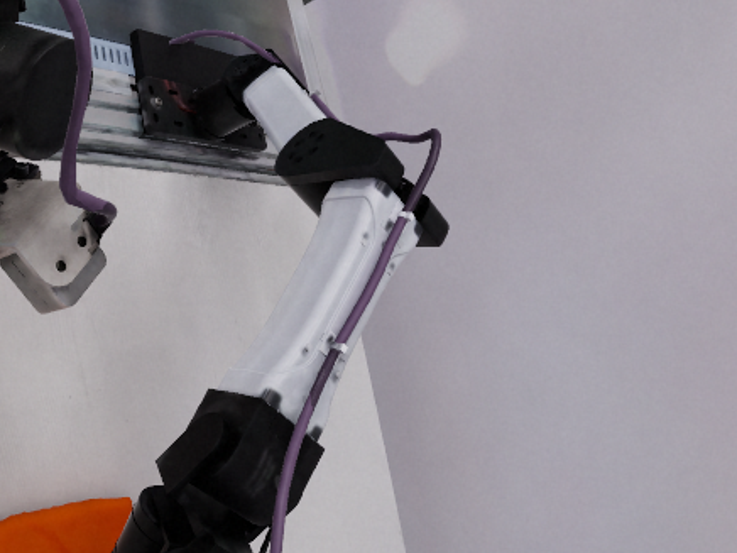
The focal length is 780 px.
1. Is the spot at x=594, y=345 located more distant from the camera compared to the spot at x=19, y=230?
yes
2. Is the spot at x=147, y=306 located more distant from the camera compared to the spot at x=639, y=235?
no
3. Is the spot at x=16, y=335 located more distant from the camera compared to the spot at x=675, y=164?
no
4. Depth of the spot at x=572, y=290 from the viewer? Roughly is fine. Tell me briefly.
Seen from the camera, the spot at x=572, y=290 lies at a depth of 100 centimeters.
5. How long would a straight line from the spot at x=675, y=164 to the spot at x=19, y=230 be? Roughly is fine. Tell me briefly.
The spot at x=675, y=164 and the spot at x=19, y=230 are 81 centimeters apart.
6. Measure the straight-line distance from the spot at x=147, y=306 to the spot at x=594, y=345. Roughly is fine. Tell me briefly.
The spot at x=594, y=345 lies at a distance from the spot at x=147, y=306 of about 56 centimeters.
